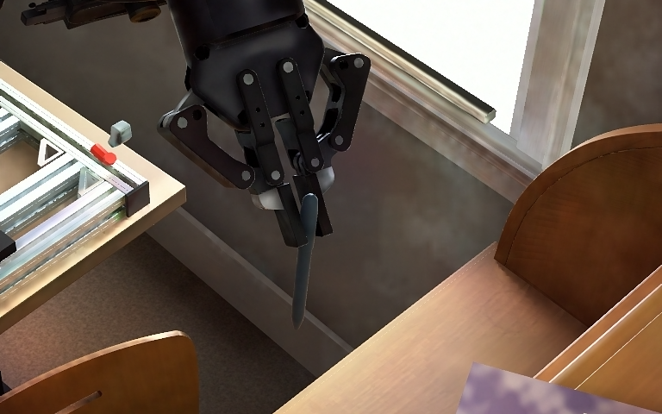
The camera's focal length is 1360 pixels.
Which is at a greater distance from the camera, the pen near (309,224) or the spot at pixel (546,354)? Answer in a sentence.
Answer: That would be the spot at pixel (546,354).
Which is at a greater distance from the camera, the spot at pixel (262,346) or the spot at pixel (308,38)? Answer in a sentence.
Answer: That would be the spot at pixel (262,346).
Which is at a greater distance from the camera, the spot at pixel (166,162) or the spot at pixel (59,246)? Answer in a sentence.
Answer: That would be the spot at pixel (166,162).
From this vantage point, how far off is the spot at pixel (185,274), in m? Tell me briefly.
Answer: Roughly 2.57 metres from the viewpoint.
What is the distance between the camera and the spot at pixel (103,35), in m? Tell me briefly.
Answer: About 2.39 metres.
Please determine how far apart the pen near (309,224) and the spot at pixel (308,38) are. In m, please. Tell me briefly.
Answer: About 0.11 metres apart.
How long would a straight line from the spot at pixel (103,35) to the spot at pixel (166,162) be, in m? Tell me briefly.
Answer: Best guess: 0.25 metres.
